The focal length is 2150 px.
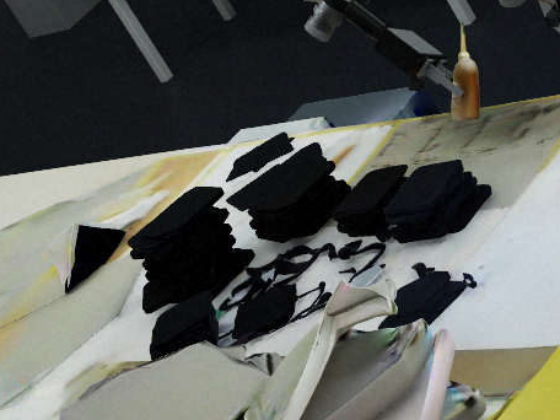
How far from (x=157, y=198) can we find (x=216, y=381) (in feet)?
4.359

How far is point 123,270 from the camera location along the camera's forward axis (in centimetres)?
434.6

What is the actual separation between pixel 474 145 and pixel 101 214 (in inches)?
40.84

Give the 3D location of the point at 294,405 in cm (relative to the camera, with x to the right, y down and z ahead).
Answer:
(2.0, 27.5, 302.4)

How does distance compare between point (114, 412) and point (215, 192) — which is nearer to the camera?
point (114, 412)

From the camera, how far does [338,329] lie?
3108 millimetres

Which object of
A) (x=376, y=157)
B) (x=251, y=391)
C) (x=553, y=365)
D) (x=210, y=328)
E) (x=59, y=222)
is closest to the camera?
(x=553, y=365)

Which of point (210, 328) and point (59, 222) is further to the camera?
point (59, 222)

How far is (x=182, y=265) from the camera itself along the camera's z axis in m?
3.965

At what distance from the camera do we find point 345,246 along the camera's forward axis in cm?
386.3

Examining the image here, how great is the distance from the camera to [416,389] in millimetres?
3023

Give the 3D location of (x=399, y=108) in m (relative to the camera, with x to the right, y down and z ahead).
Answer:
(0.273, -0.231, 4.911)

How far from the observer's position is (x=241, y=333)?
12.341 feet

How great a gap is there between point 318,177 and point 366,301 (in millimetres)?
977

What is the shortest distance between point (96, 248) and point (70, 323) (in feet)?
0.831

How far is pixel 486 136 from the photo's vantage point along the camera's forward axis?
394.7cm

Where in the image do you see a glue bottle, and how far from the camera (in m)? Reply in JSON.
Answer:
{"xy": [470, 98], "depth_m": 3.862}

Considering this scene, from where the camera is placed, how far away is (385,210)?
3.714 meters
